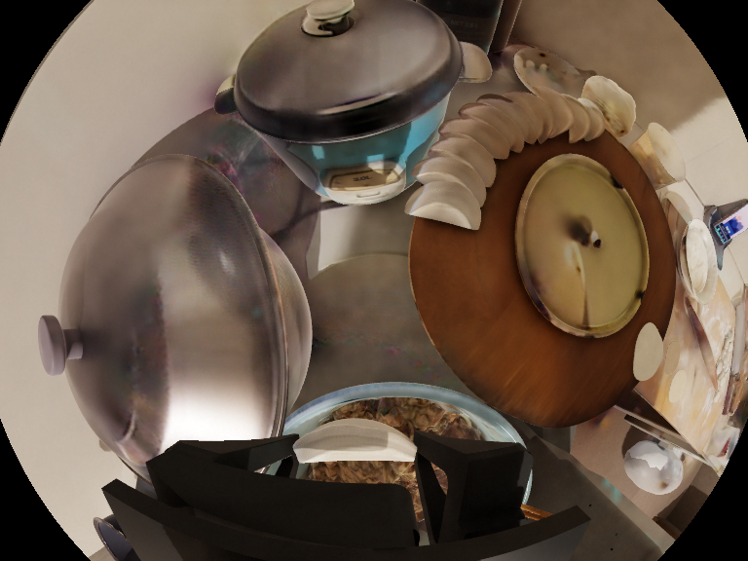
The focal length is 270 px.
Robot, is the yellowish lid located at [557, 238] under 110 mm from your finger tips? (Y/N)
N
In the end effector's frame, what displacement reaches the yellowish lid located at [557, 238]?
right: 199 mm; up: 137 mm; forward: 104 mm
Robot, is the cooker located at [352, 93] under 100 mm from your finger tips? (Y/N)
N
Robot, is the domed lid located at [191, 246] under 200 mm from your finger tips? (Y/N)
Y
